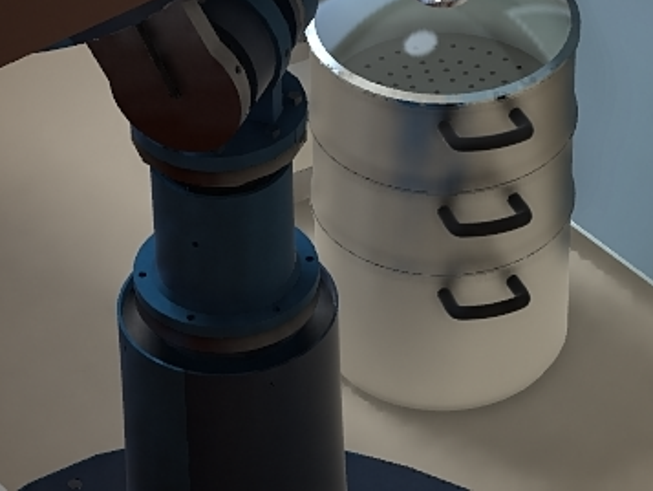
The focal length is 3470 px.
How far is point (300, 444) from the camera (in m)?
2.54
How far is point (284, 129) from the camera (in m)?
2.41
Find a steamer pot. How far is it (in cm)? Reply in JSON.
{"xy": [511, 323], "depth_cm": 335.4}
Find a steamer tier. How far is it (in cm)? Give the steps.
Location: (524, 213)
Edges: (310, 199), (573, 199)
Size in pixels = 573 - 310 = 263 px
Actual size: about 25.3 cm
Distance from the camera = focal length * actual size / size in pixels = 3470 * 25.3 / 263 = 333.8 cm
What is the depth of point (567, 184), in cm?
334.1
